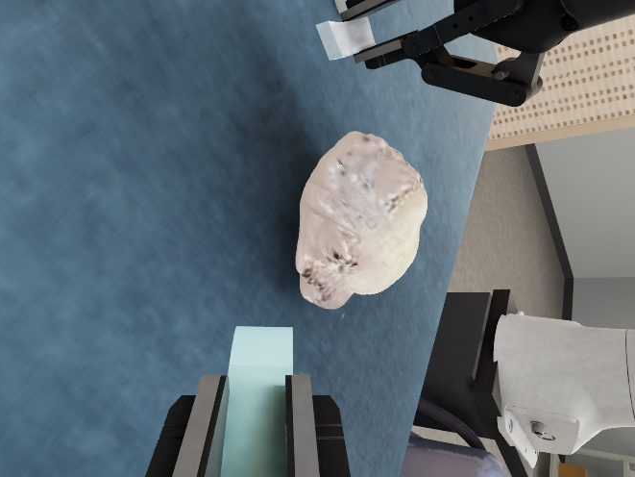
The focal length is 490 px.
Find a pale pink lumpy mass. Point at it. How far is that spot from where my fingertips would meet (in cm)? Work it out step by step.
Where the fingertips would meet: pixel (255, 420), depth: about 13.1 cm
Pale pink lumpy mass: pixel (363, 215), depth: about 30.5 cm
Ahead = object depth - fingertip depth = 30.5 - 13.1 = 17.4 cm
Right of the fingertips: about 5.5 cm
Down from the fingertips: about -4.9 cm
Straight-line distance = sqrt(ahead^2 + right^2 + down^2) = sqrt(17.4^2 + 5.5^2 + (-4.9)^2) = 18.9 cm
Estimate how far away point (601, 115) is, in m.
1.188
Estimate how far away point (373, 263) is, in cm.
30.8
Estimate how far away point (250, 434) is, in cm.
12.9
